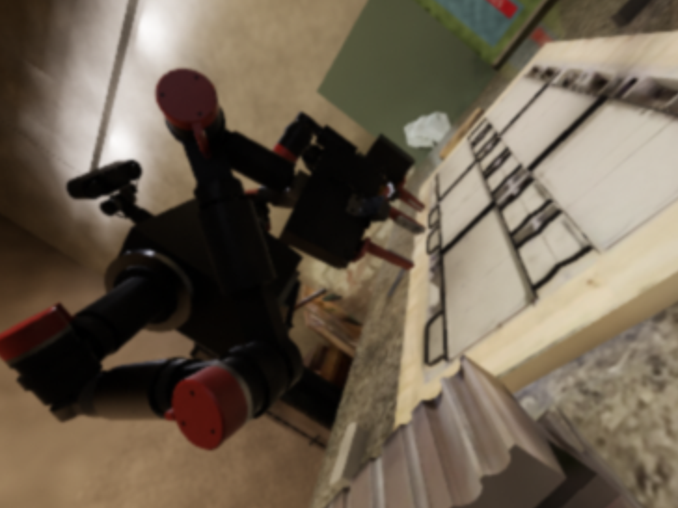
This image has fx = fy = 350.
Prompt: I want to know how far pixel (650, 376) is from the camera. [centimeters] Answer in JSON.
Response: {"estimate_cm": 18.3}

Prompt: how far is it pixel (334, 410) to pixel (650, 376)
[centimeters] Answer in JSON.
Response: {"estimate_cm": 86.4}

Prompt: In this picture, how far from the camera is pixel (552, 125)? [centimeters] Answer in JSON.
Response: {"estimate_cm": 43.8}

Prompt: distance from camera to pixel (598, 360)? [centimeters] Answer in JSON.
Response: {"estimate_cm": 21.5}

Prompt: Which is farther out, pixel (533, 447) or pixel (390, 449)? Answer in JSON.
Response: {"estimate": "pixel (390, 449)"}

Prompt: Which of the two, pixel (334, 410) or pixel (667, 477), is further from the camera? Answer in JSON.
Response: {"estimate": "pixel (334, 410)"}

